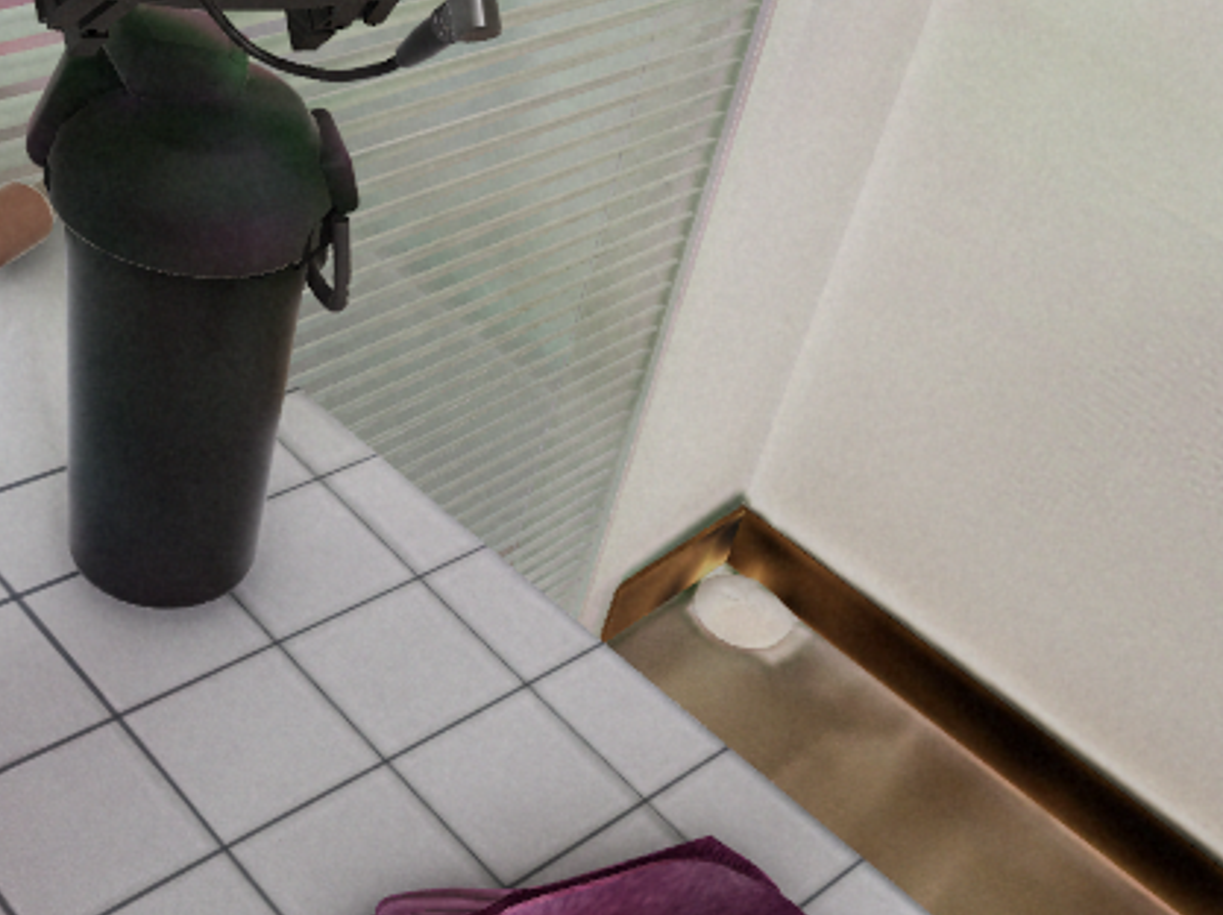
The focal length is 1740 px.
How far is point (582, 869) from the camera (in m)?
0.617
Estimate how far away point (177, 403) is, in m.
0.582
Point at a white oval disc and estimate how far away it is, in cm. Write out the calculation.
Location: (743, 626)
Opposite edges: (704, 582), (777, 640)
Apparent size = √((777 - 704)² + (640 - 582)²) = 93 px
Physical size ≈ 10.4 cm
Distance = focal length × physical size / apparent size = 1740 × 10.4 / 93 = 194.6 cm
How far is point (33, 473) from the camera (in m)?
0.691
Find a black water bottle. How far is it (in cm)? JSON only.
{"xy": [145, 414], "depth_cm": 58.5}
